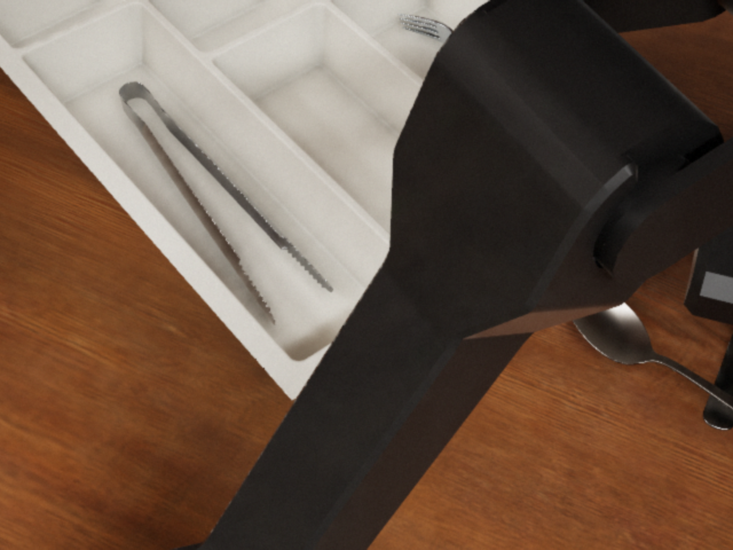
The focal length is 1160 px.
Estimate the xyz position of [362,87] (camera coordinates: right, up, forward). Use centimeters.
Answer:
(-0.3, 13.4, 82.5)

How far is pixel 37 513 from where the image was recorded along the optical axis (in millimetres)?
645

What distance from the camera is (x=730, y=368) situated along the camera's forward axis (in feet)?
2.273

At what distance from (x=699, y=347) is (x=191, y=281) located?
0.310 meters

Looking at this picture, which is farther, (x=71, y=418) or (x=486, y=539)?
(x=71, y=418)

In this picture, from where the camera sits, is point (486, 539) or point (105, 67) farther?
point (105, 67)

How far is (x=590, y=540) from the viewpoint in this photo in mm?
632

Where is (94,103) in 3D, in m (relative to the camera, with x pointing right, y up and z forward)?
(-0.196, 0.123, 0.833)

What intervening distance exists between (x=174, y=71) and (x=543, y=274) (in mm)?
578

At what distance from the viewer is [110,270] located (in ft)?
2.445

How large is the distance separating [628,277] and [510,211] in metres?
0.036

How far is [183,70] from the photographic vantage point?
32.03 inches

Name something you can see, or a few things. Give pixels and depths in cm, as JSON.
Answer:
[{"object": "silver fork", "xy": [444, 32], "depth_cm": 84.8}, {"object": "silver spoon", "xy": [628, 329], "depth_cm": 70.9}]

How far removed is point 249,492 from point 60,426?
311mm

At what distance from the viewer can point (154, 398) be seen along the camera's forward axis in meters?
0.689

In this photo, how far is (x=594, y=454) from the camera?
26.12 inches

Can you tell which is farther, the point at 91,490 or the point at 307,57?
the point at 307,57

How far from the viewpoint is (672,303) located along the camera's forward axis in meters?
0.726
